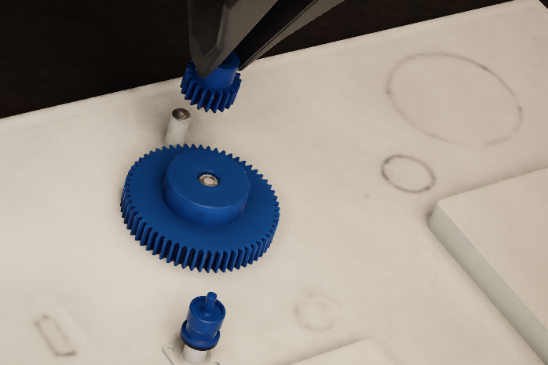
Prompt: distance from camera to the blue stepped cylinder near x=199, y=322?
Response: 665 mm

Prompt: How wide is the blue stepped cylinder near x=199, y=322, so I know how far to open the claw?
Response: 13 mm

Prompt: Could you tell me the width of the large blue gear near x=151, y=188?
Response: 61 mm

